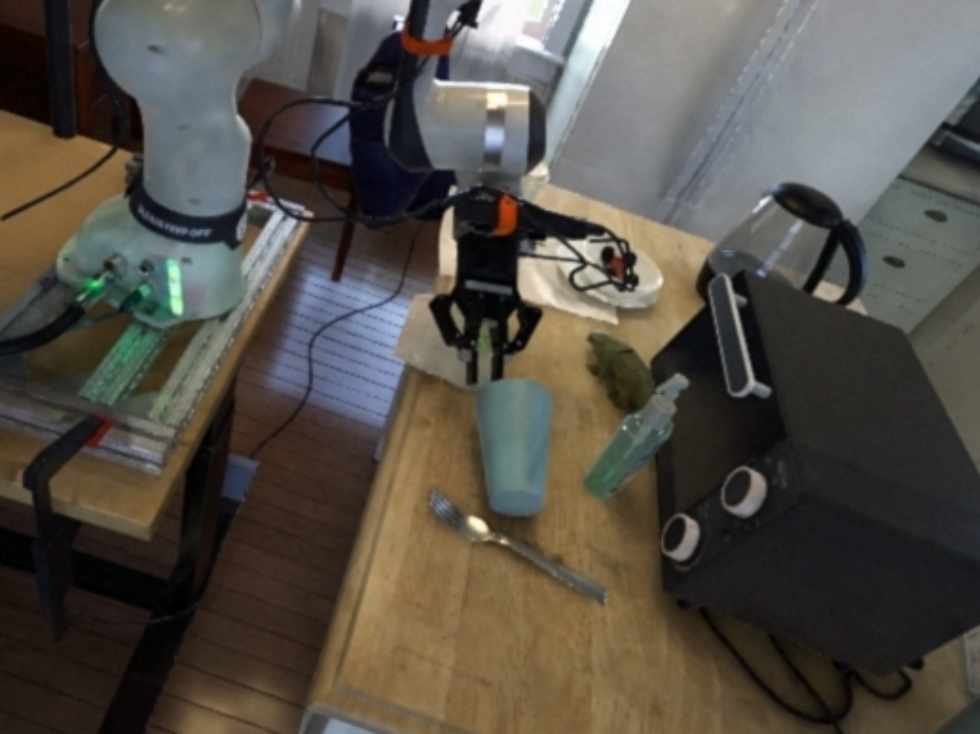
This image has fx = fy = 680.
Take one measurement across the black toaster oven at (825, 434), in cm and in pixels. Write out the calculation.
True size ≈ 40.0 cm
Endpoints: (818, 296), (838, 671)
Apparent size = √((838 − 818)² + (671 − 296)²) = 376 px
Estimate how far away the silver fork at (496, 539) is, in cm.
66.3
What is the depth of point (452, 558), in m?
0.67
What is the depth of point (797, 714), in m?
0.63
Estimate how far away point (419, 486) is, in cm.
71.9
